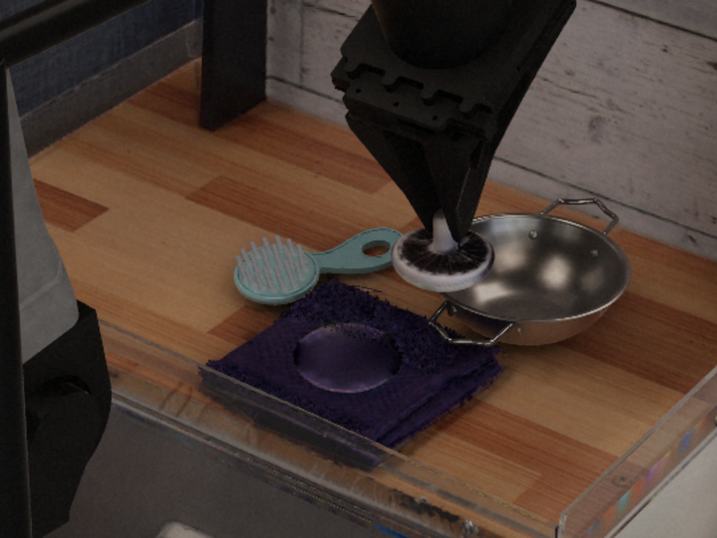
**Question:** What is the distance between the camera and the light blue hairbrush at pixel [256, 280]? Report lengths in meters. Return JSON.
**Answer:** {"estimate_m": 1.27}

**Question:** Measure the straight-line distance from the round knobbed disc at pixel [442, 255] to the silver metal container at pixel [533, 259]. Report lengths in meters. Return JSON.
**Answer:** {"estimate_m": 0.09}

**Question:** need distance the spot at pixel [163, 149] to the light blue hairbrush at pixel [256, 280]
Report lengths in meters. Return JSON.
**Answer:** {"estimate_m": 0.16}

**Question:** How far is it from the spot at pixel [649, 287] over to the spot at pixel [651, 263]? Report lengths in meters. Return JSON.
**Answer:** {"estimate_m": 0.02}

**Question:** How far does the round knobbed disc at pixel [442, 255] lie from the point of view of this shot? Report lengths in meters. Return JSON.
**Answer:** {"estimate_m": 1.21}

